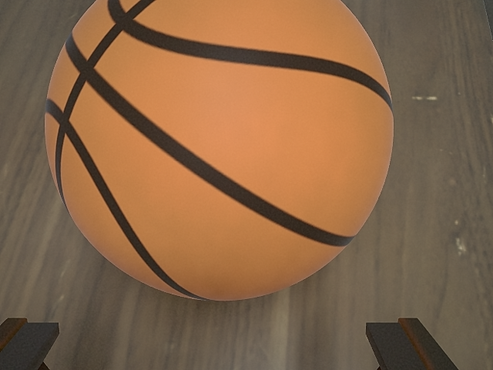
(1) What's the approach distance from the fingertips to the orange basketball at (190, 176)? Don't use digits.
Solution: seven millimetres
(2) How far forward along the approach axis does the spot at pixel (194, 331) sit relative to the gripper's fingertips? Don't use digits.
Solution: sixty-seven millimetres
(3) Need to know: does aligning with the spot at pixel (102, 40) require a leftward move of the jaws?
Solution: yes
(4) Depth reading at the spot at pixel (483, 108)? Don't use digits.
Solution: two hundred fifty-eight millimetres
